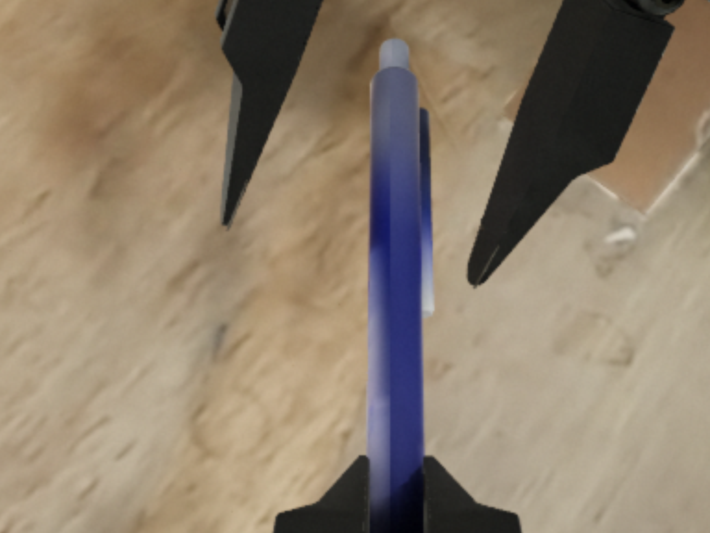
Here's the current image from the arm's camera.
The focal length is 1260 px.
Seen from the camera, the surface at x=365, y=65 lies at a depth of 413 mm.
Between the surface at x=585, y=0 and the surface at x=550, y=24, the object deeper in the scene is the surface at x=550, y=24.
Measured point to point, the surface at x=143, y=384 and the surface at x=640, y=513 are 151 mm apart.
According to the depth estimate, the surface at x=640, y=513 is 363 mm from the camera.
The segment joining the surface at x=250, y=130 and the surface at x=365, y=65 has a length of 206 mm.
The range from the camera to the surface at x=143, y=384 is 380 mm.
